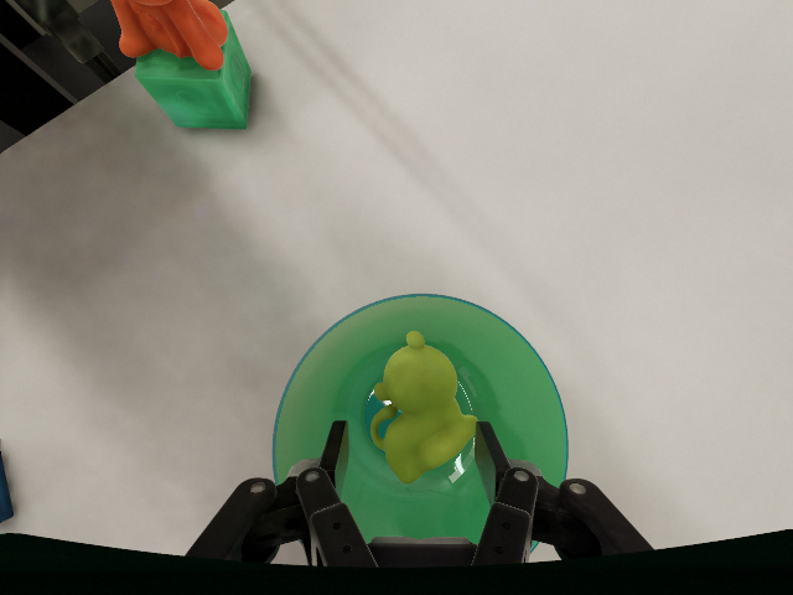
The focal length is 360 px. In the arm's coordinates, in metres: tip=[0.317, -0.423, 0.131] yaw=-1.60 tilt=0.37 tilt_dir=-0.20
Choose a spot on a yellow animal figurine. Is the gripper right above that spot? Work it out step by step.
Yellow animal figurine: pixel (418, 439)
Where the gripper would land: (399, 408)
Offset right in the picture ≈ 0.010 m
Offset up in the picture ≈ -0.015 m
Picture right, in the arm's axes = (cos(yaw), sin(yaw)) = (cos(-1.60), sin(-1.60)) = (-0.029, -1.000)
Picture up, in the arm's axes = (-sin(yaw), cos(yaw)) = (1.000, -0.029)
Move = offset right × picture right + offset up × picture up = 0.010 × (-0.029, -1.000) + (-0.015) × (1.000, -0.029) = (-0.015, -0.010) m
New position = tip + move = (0.317, -0.423) + (-0.015, -0.010) = (0.302, -0.433) m
Length of the move = √((-0.015)² + (-0.010)²) = 0.018 m
Lined up (within 0.02 m)? 0.018 < 0.02, so yes
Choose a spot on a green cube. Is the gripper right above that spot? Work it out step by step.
Green cube: pixel (176, 88)
Where the gripper would land: (399, 408)
Offset right in the picture ≈ -0.154 m
Offset up in the picture ≈ 0.216 m
Picture right, in the arm's axes = (cos(yaw), sin(yaw)) = (cos(-1.60), sin(-1.60)) = (-0.029, -1.000)
Picture up, in the arm's axes = (-sin(yaw), cos(yaw)) = (1.000, -0.029)
Move = offset right × picture right + offset up × picture up = -0.154 × (-0.029, -1.000) + 0.216 × (1.000, -0.029) = (0.220, 0.148) m
New position = tip + move = (0.317, -0.423) + (0.220, 0.148) = (0.537, -0.275) m
Length of the move = √(0.220² + 0.148²) = 0.265 m
Lined up (within 0.02 m)? 0.265 ≥ 0.02, so no
